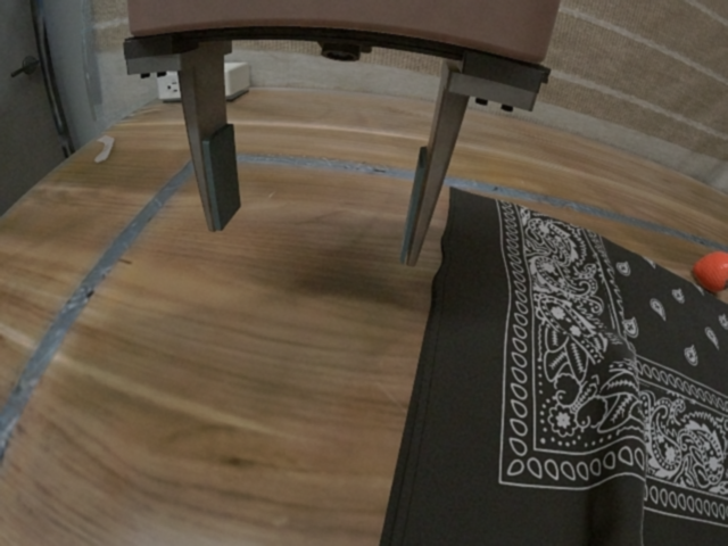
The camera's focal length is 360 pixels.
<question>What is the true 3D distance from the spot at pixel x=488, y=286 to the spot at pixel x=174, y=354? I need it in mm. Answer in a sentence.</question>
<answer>The straight-line distance between the spot at pixel x=488, y=286 and the spot at pixel x=174, y=354 is 192 mm.</answer>
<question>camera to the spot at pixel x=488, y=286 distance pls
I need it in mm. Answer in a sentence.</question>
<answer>The z-distance from the camera to the spot at pixel x=488, y=286 is 223 mm.</answer>
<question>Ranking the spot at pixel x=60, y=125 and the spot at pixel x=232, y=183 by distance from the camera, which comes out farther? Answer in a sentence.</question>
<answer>From the camera's viewpoint, the farther of the spot at pixel x=60, y=125 and the spot at pixel x=232, y=183 is the spot at pixel x=60, y=125.</answer>
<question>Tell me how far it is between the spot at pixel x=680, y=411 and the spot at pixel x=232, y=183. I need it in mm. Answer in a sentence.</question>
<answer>Taking depth into account, the spot at pixel x=680, y=411 and the spot at pixel x=232, y=183 are 292 mm apart.</answer>
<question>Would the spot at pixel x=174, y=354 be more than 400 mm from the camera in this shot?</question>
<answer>no</answer>
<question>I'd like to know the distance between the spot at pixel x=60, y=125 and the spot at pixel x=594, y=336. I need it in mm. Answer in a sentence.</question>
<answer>A string stretched from the spot at pixel x=60, y=125 to the spot at pixel x=594, y=336 would measure 2035 mm.</answer>
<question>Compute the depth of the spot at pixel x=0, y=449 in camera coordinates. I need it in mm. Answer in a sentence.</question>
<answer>The z-distance from the camera to the spot at pixel x=0, y=449 is 107 mm.</answer>
